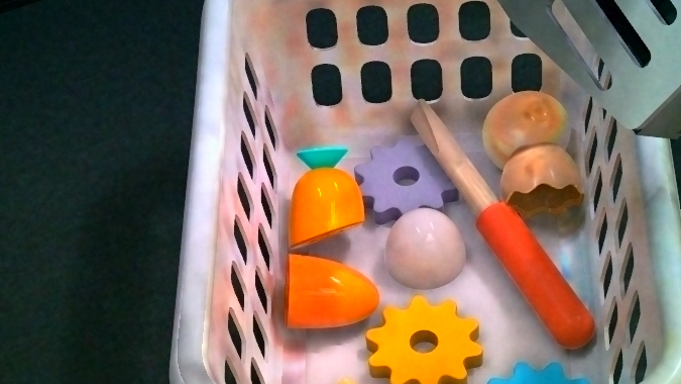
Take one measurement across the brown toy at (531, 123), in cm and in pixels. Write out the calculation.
Real size ~ 4.4 cm
Edges: (483, 139), (566, 113)
Apparent size = sqrt((566 - 483)**2 + (139 - 113)**2) = 87 px
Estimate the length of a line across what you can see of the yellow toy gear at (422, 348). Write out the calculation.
Real size ~ 4.6 cm
Edges: (373, 354), (476, 342)
Apparent size = sqrt((476 - 373)**2 + (354 - 342)**2) = 104 px
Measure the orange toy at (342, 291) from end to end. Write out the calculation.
Real size ~ 4.3 cm
Edges: (284, 291), (377, 291)
Apparent size = 377 - 284 = 93 px
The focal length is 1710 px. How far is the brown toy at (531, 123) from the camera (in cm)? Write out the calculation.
Depth = focal length * real size / apparent size = 1710 * 4.4 / 87 = 86.5 cm
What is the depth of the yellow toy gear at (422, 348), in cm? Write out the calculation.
Depth = focal length * real size / apparent size = 1710 * 4.6 / 104 = 75.6 cm
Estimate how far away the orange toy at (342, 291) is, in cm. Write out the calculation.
Depth = focal length * real size / apparent size = 1710 * 4.3 / 93 = 79.1 cm
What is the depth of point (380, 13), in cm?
92.9
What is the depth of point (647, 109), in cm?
52.3
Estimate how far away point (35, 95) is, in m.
0.915
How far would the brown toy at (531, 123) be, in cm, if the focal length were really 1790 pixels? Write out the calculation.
Depth = focal length * real size / apparent size = 1790 * 4.4 / 87 = 90.5 cm
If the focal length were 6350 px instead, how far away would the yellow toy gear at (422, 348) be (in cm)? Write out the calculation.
Depth = focal length * real size / apparent size = 6350 * 4.6 / 104 = 280.9 cm
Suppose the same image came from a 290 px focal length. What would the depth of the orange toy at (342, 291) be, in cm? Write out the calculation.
Depth = focal length * real size / apparent size = 290 * 4.3 / 93 = 13.4 cm
